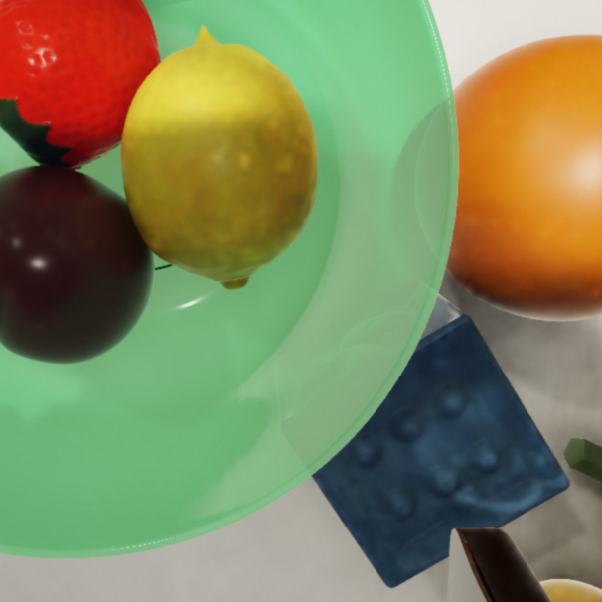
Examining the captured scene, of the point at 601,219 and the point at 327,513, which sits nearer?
the point at 601,219

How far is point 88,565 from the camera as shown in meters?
0.217

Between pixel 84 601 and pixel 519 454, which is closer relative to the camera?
pixel 519 454

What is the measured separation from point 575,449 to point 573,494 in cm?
3.3

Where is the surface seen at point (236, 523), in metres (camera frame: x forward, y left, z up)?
(0.216, 0.022, -0.076)

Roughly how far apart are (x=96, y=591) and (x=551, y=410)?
16.9 centimetres

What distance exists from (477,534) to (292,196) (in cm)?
9.3

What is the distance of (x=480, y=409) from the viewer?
0.158 meters

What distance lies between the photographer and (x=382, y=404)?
157 millimetres

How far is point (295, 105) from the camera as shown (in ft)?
0.496

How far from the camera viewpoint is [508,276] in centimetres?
14.6

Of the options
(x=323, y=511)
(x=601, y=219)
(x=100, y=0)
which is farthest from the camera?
(x=323, y=511)

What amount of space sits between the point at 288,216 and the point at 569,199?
6.3cm

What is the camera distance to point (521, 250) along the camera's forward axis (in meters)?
0.140

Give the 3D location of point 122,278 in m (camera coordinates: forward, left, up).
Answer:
(0.155, 0.045, 0.006)

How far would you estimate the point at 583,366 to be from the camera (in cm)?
21.2

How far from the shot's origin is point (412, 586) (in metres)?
0.224

